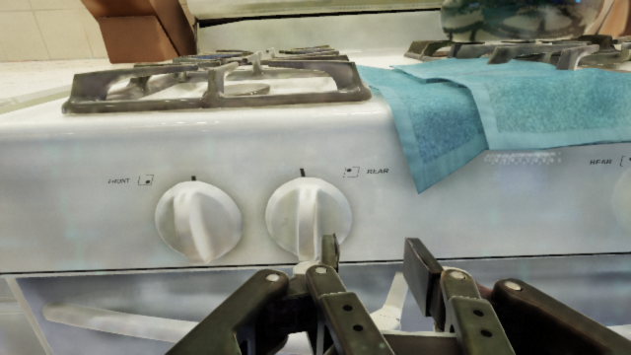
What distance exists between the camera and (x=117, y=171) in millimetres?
221

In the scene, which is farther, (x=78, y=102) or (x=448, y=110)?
(x=78, y=102)

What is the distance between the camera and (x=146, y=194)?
224 mm

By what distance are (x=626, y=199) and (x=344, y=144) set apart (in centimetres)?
20.3

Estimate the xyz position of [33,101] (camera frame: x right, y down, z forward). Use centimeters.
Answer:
(-26.5, -7.2, 29.5)

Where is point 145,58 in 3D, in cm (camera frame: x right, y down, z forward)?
(-32.6, -22.7, 60.2)

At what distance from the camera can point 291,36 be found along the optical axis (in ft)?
2.304

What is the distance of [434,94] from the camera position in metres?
0.221

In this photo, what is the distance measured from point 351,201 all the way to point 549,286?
0.592 ft

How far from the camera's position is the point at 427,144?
0.655 ft

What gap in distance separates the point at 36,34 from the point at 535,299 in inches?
43.09

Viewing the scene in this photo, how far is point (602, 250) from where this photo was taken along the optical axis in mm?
228

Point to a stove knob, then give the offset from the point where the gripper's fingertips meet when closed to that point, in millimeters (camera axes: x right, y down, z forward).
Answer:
(310, 215), offset (-32, -17, 23)

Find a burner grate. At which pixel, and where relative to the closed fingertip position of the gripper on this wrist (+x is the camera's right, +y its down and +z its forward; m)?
(88, 84), offset (-0.220, -0.119, 0.095)

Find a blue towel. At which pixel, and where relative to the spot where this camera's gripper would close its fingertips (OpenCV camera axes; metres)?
(440,130), offset (0.050, -0.070, 0.029)

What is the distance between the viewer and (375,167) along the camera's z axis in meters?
0.220

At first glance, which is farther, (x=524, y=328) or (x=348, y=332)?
(x=524, y=328)

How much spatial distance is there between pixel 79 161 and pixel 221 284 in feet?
0.447

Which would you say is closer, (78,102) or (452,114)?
(452,114)

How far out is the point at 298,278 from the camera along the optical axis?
0.414 feet
